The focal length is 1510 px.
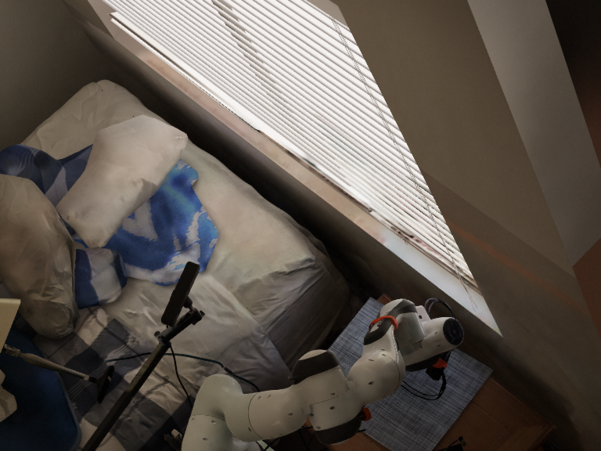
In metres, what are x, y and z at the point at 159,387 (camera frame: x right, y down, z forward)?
(-0.398, 0.458, 4.266)

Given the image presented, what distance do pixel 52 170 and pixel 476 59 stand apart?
2396 mm

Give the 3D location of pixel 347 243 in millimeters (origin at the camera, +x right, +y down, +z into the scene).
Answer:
(142, 55, 4551)

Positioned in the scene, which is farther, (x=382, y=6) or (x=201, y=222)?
(x=201, y=222)

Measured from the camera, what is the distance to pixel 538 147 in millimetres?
3543

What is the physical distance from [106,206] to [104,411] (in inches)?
23.59

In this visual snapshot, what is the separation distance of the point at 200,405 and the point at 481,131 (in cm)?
117.3

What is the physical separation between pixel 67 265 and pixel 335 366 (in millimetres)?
1284

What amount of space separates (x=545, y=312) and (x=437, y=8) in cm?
111.4

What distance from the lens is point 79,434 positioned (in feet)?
13.886

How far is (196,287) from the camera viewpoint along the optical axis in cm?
441.7

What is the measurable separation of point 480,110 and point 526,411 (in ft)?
4.624

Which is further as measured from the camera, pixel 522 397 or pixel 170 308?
pixel 522 397

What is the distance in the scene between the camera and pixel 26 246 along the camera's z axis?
4384 mm

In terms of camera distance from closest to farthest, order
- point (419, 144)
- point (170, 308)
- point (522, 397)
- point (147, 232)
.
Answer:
1. point (419, 144)
2. point (170, 308)
3. point (522, 397)
4. point (147, 232)

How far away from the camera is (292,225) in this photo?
443.5cm

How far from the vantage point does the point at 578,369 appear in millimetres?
3523

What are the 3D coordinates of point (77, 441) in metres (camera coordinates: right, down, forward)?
(-0.621, 0.604, 4.223)

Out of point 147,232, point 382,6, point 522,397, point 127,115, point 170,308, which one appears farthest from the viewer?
point 127,115

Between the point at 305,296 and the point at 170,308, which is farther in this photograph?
the point at 305,296

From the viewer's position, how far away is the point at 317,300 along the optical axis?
441.6 cm

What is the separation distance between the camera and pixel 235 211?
4527 millimetres

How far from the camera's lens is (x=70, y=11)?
526.5 centimetres
